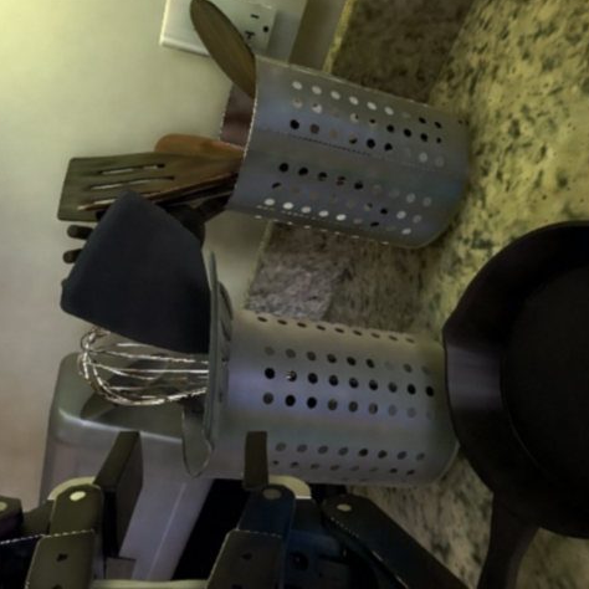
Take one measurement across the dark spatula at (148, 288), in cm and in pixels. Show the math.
Physical size ≈ 7.6 cm
Edges: (128, 338), (177, 221)
Size in pixels = sqrt((177 - 128)^2 + (338 - 221)^2) = 127 px
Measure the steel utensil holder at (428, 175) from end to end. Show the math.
Physical size ≈ 21.4 cm
Edges: (221, 127), (467, 190)
Size in pixels = sqrt((467 - 221)^2 + (190 - 127)^2) = 254 px
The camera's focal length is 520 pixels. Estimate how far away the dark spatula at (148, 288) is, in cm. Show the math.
Distance = focal length * physical size / size in pixels = 520 * 7.6 / 127 = 31.1 cm
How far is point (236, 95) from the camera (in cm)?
44.3
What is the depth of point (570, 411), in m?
0.285
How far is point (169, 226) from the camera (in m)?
0.301
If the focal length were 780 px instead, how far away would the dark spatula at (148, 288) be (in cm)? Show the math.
Distance = focal length * physical size / size in pixels = 780 * 7.6 / 127 = 46.7 cm
